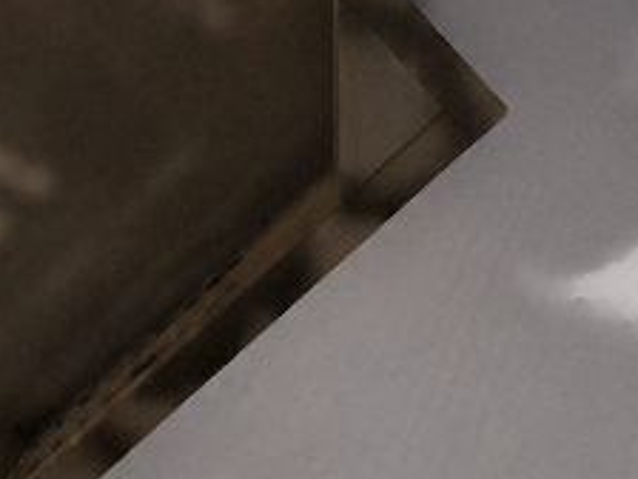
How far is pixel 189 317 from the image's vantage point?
22.9 cm

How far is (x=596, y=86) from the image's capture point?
0.825 feet

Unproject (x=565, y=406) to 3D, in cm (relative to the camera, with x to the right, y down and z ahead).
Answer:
(6.1, 4.1, 27.0)

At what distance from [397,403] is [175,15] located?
110mm

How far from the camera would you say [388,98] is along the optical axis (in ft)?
0.65

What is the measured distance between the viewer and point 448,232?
259 mm

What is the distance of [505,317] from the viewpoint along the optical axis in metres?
0.27

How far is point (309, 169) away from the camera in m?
0.25

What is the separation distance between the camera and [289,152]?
24.9 centimetres

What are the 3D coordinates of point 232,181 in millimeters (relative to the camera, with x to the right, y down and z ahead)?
(-21, -14, 250)

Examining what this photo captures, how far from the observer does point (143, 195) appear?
25.1cm

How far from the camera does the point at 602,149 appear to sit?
255 millimetres

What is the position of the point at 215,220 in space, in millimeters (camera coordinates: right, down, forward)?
(-25, -5, 252)
